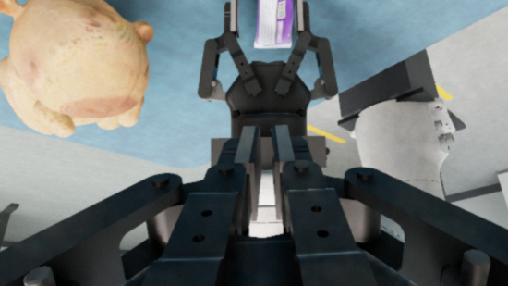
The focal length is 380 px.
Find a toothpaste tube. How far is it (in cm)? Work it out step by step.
Position in the image: (270, 17)
Opposite edges: (257, 10), (293, 12)
Size in the image = sqrt((293 - 257)^2 + (12 - 10)^2) = 36 px
Actual size ≈ 4.0 cm
Depth = focal length * actual size / size in the image = 380 * 4.0 / 36 = 42.2 cm
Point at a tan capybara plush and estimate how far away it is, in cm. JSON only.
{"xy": [100, 65], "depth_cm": 32.5}
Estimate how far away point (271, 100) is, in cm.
36.9
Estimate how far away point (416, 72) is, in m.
0.682
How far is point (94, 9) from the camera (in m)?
0.333
